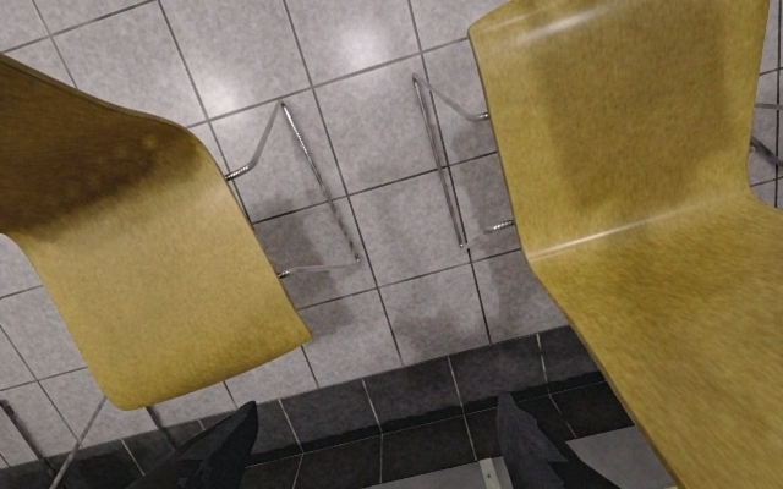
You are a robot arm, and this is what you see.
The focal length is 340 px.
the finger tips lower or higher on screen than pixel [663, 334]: lower
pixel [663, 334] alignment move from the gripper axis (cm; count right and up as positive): 32.4, -11.9
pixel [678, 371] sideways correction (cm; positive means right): 30.7
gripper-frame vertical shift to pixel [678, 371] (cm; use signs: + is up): -13.5
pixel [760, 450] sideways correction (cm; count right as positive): 31.4
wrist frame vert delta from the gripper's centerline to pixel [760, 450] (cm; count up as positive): -15.4
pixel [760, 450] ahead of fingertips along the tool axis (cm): 13.6
